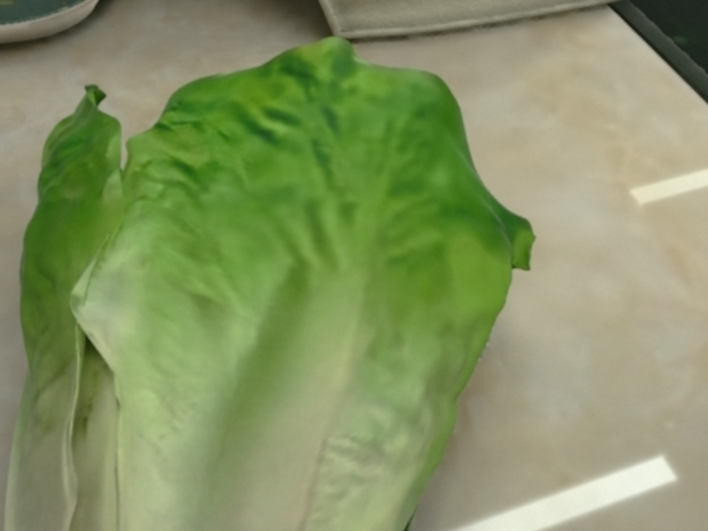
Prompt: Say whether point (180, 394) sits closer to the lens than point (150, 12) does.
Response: yes

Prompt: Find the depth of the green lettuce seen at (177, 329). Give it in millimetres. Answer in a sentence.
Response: I'd estimate 186 mm.

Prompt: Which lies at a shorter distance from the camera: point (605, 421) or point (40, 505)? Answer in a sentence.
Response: Point (40, 505) is in front.

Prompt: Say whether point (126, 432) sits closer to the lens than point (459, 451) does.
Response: yes

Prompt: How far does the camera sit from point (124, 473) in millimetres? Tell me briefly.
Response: Roughly 174 mm from the viewpoint.

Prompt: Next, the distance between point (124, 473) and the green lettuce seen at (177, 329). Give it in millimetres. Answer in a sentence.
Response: I'd say 32 mm.

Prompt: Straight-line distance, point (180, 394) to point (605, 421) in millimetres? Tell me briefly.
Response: Looks like 145 mm.

